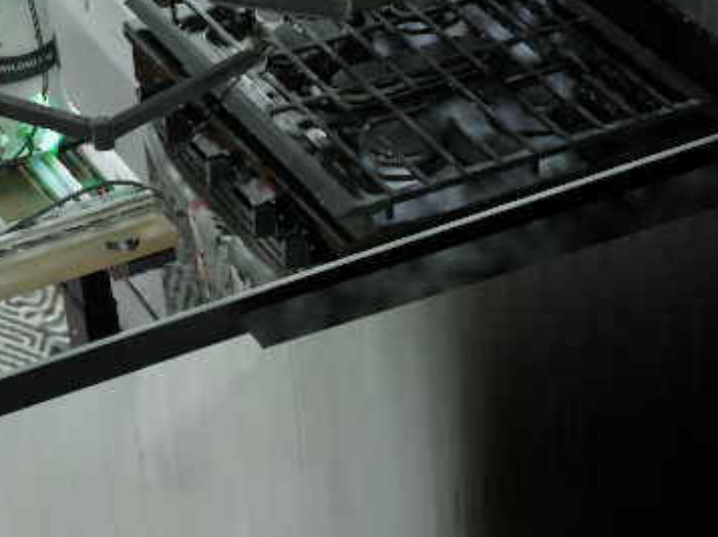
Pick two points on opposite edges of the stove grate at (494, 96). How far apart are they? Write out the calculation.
Real size ≈ 54.5 cm
Edge pixels: (279, 160), (651, 50)
Apparent size = √((651 − 279)² + (160 − 50)²) = 388 px
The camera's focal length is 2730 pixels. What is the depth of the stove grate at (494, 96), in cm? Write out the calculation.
Depth = focal length × real size ÷ apparent size = 2730 × 54.5 ÷ 388 = 383.5 cm
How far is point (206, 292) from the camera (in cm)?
388.4
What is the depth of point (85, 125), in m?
3.19
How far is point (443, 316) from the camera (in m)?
3.46
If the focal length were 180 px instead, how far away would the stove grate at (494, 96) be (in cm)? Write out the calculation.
Depth = focal length × real size ÷ apparent size = 180 × 54.5 ÷ 388 = 25.3 cm
